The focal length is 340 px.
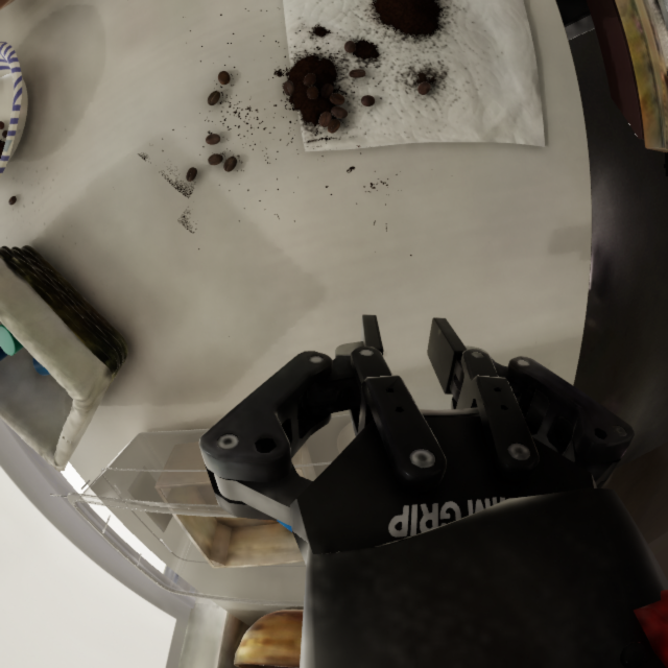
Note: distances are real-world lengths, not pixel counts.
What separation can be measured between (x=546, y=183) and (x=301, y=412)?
239mm

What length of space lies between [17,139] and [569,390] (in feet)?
1.356

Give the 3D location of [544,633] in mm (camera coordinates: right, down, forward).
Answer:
(23, 33, 21)

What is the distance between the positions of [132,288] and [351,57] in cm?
24.0

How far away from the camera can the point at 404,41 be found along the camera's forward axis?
0.524 feet

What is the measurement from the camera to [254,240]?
0.744 ft

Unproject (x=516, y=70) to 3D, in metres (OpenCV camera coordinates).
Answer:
(0.130, -0.188, 0.162)

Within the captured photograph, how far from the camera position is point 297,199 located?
214 millimetres

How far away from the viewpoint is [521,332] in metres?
0.258

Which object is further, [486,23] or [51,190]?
[51,190]

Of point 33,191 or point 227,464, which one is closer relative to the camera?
point 227,464

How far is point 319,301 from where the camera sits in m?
0.247

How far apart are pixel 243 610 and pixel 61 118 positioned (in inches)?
36.92

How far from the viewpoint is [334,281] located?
240 millimetres

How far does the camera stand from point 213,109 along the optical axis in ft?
0.601

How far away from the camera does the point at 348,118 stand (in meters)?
0.187
